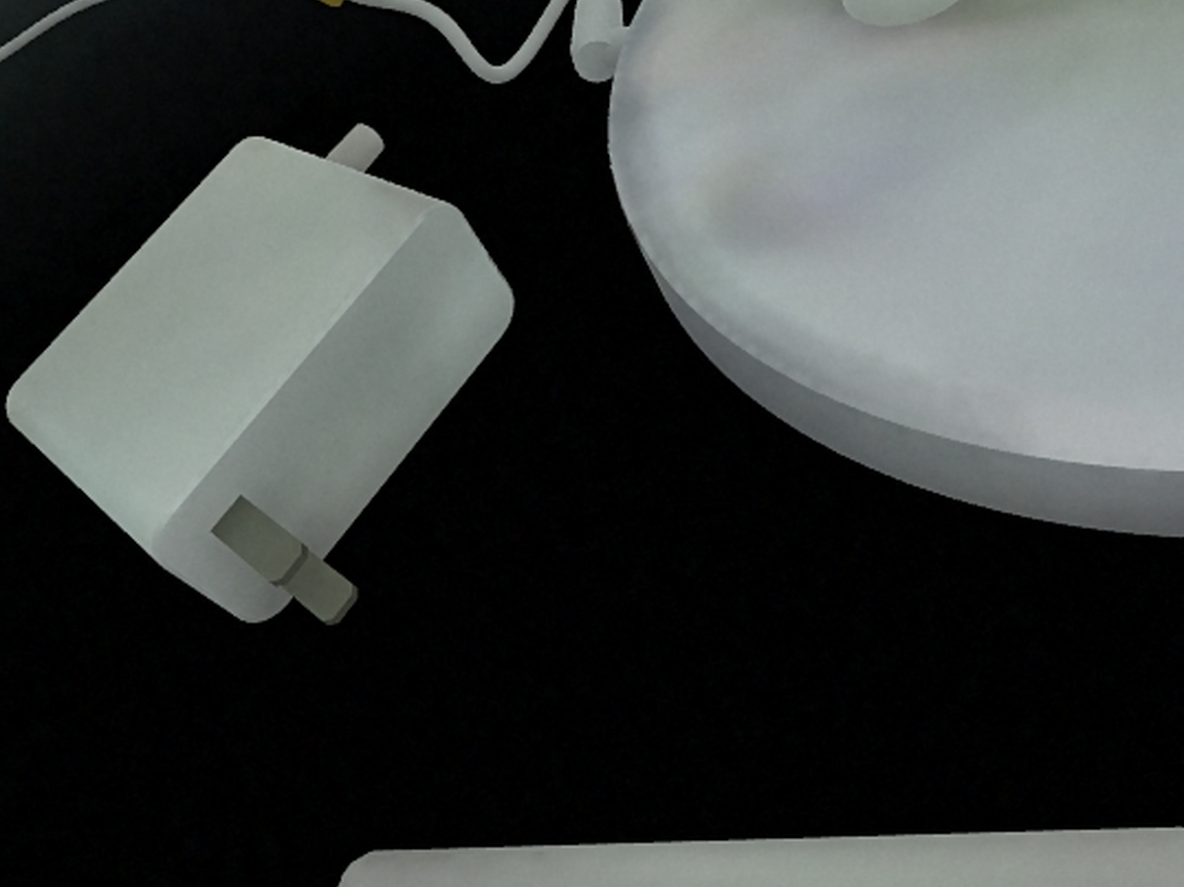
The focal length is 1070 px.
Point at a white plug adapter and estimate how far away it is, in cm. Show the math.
Location: (249, 401)
Edges: (138, 543), (453, 205)
Size in pixels = sqrt((453 - 138)^2 + (543 - 205)^2) = 462 px
Actual size ≈ 6.4 cm
Depth = focal length * actual size / size in pixels = 1070 * 6.4 / 462 = 14.8 cm
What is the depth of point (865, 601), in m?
0.125
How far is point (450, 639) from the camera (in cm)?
14.6
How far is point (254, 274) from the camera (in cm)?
16.2
